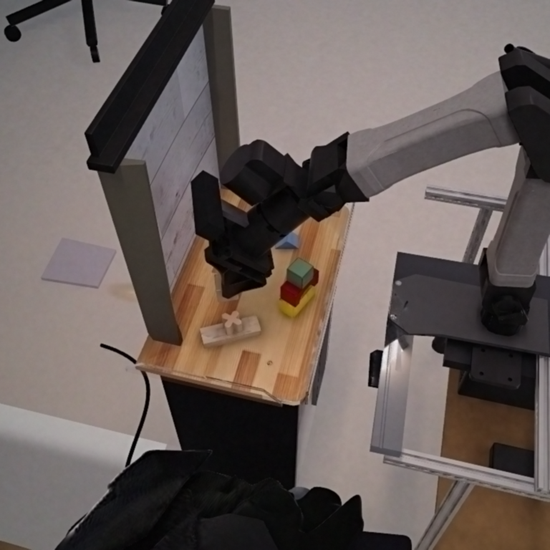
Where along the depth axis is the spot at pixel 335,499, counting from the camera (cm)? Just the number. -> 86.8
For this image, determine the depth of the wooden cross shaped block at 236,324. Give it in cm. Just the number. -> 94.5
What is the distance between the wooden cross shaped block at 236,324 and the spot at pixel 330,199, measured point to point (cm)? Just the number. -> 28.4
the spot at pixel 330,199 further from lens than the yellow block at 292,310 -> No
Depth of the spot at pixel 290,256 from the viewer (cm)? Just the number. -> 107.2
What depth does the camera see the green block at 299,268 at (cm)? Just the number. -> 94.3
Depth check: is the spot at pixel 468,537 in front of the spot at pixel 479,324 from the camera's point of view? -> No
